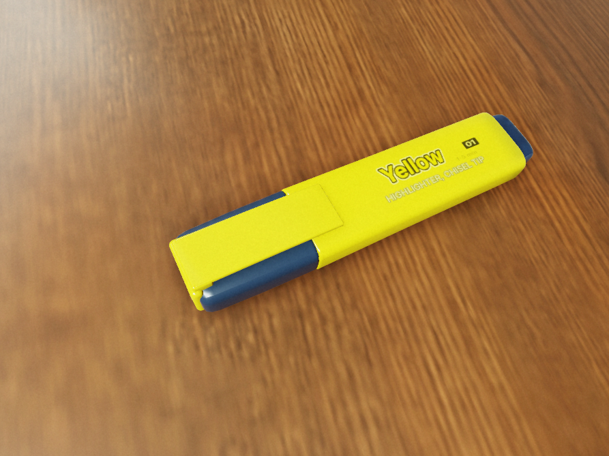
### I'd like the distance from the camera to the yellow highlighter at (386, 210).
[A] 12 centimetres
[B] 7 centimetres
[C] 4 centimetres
A

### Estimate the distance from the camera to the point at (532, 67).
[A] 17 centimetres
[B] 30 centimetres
A

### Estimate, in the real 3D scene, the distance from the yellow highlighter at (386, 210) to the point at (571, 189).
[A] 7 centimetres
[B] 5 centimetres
A

